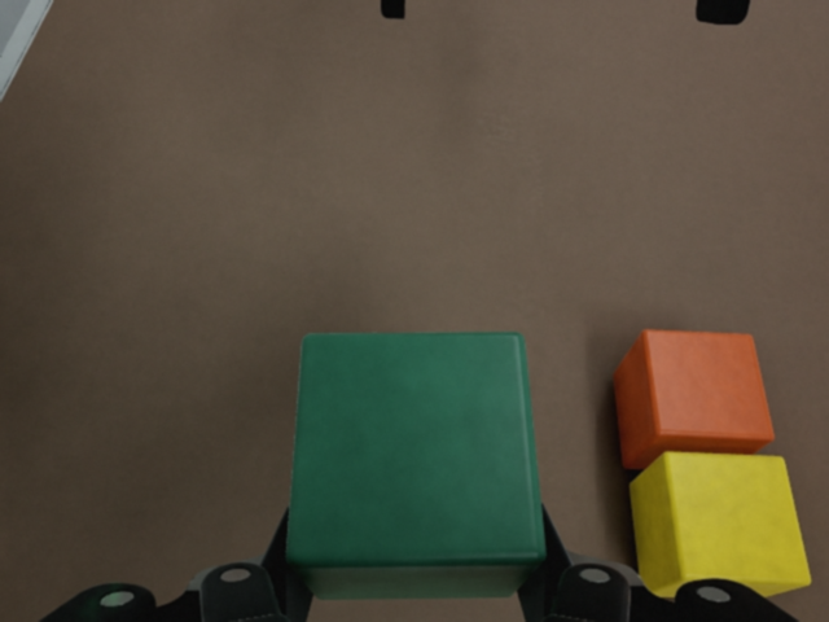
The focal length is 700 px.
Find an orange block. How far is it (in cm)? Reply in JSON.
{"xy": [675, 402], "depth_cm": 29.6}
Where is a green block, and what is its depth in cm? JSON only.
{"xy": [384, 433], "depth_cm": 14.4}
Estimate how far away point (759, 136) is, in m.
0.437
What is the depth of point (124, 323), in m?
0.363
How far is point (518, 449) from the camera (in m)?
0.143
